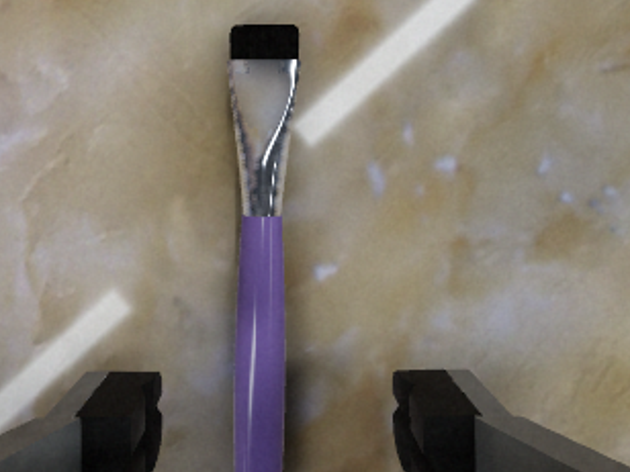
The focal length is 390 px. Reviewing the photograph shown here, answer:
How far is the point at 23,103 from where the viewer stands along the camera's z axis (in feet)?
0.34

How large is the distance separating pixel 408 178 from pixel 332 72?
1.56 inches

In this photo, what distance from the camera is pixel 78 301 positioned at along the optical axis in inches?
4.67

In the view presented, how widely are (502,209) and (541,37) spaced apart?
53mm

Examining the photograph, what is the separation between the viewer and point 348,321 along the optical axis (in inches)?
5.06

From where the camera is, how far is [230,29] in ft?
0.35

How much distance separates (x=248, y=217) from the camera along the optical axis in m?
0.11

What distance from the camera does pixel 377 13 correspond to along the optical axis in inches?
4.30

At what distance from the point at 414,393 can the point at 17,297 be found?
11.5cm

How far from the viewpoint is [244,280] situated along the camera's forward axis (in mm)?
110

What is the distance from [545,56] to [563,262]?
6.3 centimetres

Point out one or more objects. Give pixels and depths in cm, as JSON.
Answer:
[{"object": "purple makeup brush", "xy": [260, 436], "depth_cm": 11.6}]

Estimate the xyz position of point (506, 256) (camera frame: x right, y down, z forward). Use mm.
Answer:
(56, 2, 129)

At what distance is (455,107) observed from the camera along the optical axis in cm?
11.8

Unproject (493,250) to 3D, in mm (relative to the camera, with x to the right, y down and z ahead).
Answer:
(52, 0, 129)
